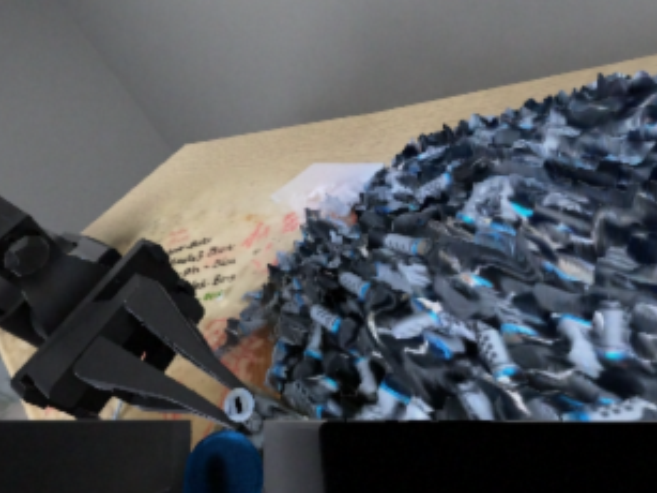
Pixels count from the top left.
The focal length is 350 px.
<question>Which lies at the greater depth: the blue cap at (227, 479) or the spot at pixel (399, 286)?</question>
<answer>The spot at pixel (399, 286)</answer>
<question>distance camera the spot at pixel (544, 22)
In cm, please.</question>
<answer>153.8 cm</answer>
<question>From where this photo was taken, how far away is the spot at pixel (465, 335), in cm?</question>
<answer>23.5 cm</answer>
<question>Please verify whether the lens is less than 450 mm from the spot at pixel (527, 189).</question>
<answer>Yes</answer>
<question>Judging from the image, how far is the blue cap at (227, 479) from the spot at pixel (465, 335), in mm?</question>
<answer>197 mm</answer>
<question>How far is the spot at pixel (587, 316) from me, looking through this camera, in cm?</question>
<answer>23.4 cm</answer>
